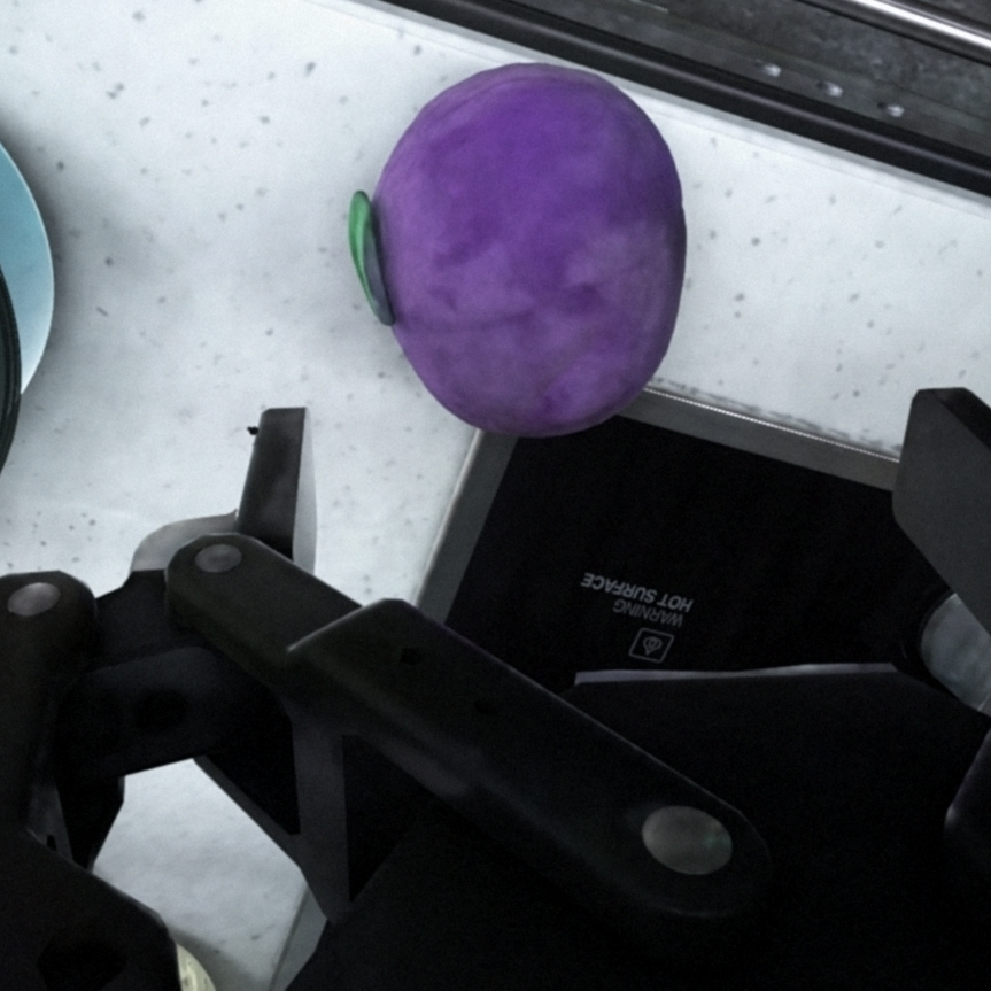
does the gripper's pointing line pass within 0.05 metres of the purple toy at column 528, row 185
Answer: Yes.
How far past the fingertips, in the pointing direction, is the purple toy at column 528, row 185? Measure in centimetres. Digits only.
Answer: 5.6
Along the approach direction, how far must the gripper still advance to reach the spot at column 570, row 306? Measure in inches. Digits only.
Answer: 2.1
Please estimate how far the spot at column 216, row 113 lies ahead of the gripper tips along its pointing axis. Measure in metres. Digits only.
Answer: 0.117
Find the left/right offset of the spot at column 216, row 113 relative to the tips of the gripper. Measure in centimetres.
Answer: 7.1 to the left
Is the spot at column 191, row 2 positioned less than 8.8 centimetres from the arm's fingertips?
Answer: No.
